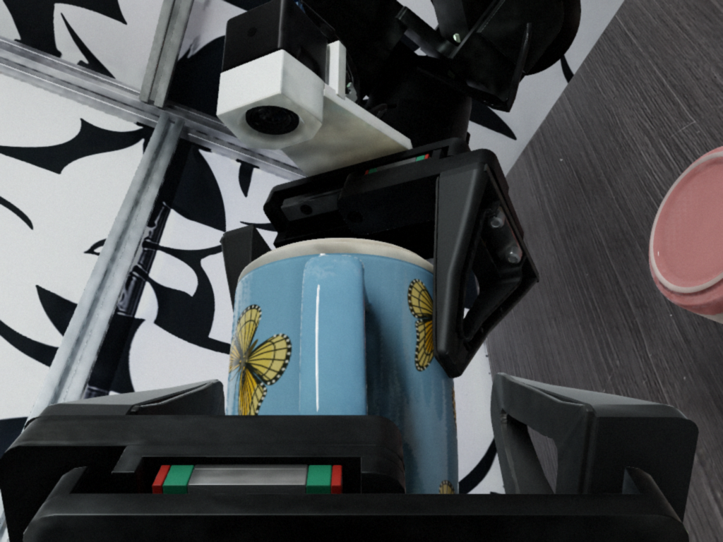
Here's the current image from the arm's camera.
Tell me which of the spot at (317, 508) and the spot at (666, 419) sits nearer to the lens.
The spot at (317, 508)

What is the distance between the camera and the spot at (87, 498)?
11.3 centimeters

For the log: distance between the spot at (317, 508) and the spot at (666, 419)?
6.8 centimeters

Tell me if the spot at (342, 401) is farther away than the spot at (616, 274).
No

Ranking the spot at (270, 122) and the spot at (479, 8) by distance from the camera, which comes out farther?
The spot at (479, 8)

